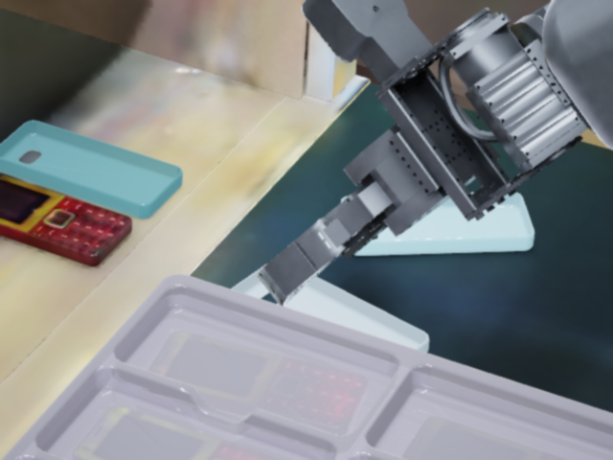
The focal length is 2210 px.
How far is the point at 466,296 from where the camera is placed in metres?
1.56

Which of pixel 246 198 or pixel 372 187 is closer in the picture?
pixel 372 187

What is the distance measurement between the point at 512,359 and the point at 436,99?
0.23m

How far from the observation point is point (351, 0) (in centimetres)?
134.1

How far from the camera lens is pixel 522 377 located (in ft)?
4.90

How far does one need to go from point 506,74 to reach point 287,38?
18.56 inches

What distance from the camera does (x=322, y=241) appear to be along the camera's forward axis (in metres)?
1.40

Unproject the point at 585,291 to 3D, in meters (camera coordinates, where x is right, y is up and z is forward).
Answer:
(0.199, -0.044, 1.576)

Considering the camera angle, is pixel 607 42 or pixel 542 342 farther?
pixel 542 342

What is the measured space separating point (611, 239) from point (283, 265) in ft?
1.04

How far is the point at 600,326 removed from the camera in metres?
1.54

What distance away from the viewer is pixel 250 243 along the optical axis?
160.3 cm

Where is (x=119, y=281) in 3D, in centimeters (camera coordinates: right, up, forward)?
(-13.2, -3.6, 155.5)

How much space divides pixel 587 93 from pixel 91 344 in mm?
747

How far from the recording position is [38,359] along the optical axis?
58.25 inches

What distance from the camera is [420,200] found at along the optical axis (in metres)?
1.36

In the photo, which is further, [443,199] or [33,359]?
[33,359]
